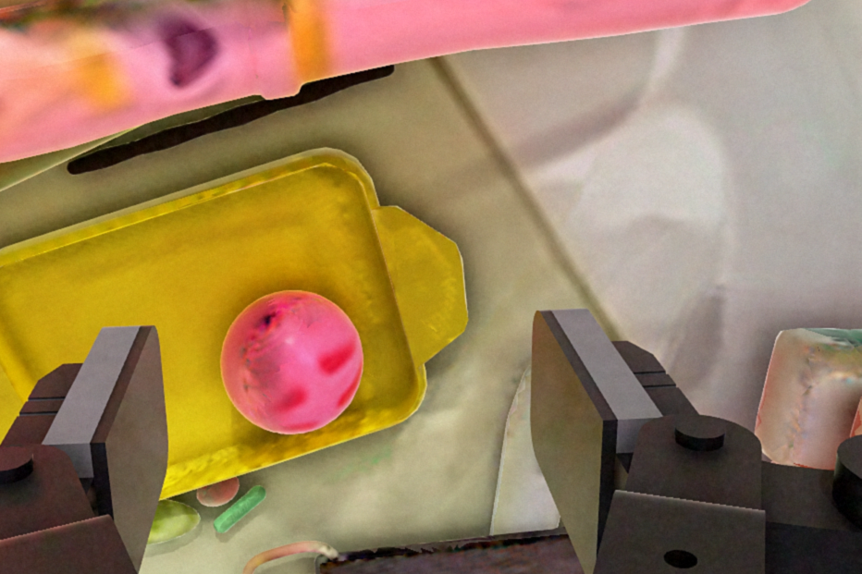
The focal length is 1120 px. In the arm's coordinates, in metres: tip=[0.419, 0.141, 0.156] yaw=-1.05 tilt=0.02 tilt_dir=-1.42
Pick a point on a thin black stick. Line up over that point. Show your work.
Thin black stick: pixel (305, 95)
Going straight down, the gripper lands at: (324, 171)
Error right in the image ≈ -0.003 m
Error up in the image ≈ 0.018 m
Image right, in the arm's axes = (cos(yaw), sin(yaw)) = (cos(-1.05), sin(-1.05)) = (0.498, -0.867)
Image up, in the arm's axes = (-sin(yaw), cos(yaw)) = (0.867, 0.498)
Move = error right · image right + error up · image up = -0.003 · (0.498, -0.867) + 0.018 · (0.867, 0.498) = (0.014, 0.012) m
Goal = tip + move = (0.419, 0.141) + (0.014, 0.012) = (0.433, 0.153) m
Length of the move = √(0.014² + 0.012²) = 0.018 m
Lined up already (within 0.02 m)? 0.018 < 0.02, so yes
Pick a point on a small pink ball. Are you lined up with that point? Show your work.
Small pink ball: pixel (267, 370)
Going straight down, the gripper lands at: (324, 171)
Error right in the image ≈ -0.015 m
Error up in the image ≈ -0.038 m
Image right, in the arm's axes = (cos(yaw), sin(yaw)) = (cos(-1.05), sin(-1.05)) = (0.498, -0.867)
Image up, in the arm's axes = (-sin(yaw), cos(yaw)) = (0.867, 0.498)
Move = error right · image right + error up · image up = -0.015 · (0.498, -0.867) + (-0.038) · (0.867, 0.498) = (-0.040, -0.006) m
Goal = tip + move = (0.419, 0.141) + (-0.040, -0.006) = (0.379, 0.135) m
Length of the move = √((-0.040)² + (-0.006)²) = 0.040 m
Lined up (within 0.02 m)? 0.040 ≥ 0.02, so no
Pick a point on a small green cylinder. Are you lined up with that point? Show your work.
Small green cylinder: pixel (219, 523)
Going straight down, the gripper lands at: (324, 171)
Error right in the image ≈ -0.031 m
Error up in the image ≈ -0.095 m
Image right, in the arm's axes = (cos(yaw), sin(yaw)) = (cos(-1.05), sin(-1.05)) = (0.498, -0.867)
Image up, in the arm's axes = (-sin(yaw), cos(yaw)) = (0.867, 0.498)
Move = error right · image right + error up · image up = -0.031 · (0.498, -0.867) + (-0.095) · (0.867, 0.498) = (-0.098, -0.020) m
Goal = tip + move = (0.419, 0.141) + (-0.098, -0.020) = (0.321, 0.121) m
Length of the move = √((-0.098)² + (-0.020)²) = 0.100 m
Lined up (within 0.02 m)? 0.100 ≥ 0.02, so no
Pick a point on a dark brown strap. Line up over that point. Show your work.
Dark brown strap: pixel (537, 573)
Going straight down, the gripper lands at: (324, 171)
Error right in the image ≈ 0.055 m
Error up in the image ≈ -0.116 m
Image right, in the arm's axes = (cos(yaw), sin(yaw)) = (cos(-1.05), sin(-1.05)) = (0.498, -0.867)
Image up, in the arm's axes = (-sin(yaw), cos(yaw)) = (0.867, 0.498)
Move = error right · image right + error up · image up = 0.055 · (0.498, -0.867) + (-0.116) · (0.867, 0.498) = (-0.073, -0.105) m
Goal = tip + move = (0.419, 0.141) + (-0.073, -0.105) = (0.346, 0.036) m
Length of the move = √((-0.073)² + (-0.105)²) = 0.128 m
Lined up already (within 0.02 m)? 0.128 ≥ 0.02, so no
